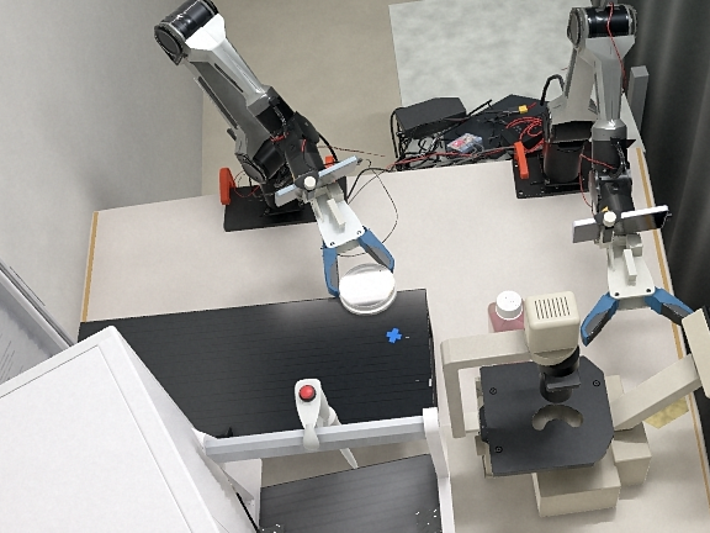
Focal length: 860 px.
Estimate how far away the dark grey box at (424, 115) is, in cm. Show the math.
Real size ≈ 14.8 cm
Endpoints: (399, 125), (461, 102)
Size in pixels = sqrt((461 - 399)^2 + (125 - 102)^2) = 66 px
Distance from the camera = focal length * real size / size in pixels = 860 * 14.8 / 66 = 192.8 cm
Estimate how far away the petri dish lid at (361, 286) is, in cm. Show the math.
Real size ≈ 9.2 cm
Endpoints: (339, 286), (395, 286)
Size in pixels = 395 - 339 = 56 px
Distance from the camera = focal length * real size / size in pixels = 860 * 9.2 / 56 = 141.3 cm
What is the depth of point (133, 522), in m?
0.772
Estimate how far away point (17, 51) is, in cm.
152.7
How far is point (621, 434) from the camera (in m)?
1.281
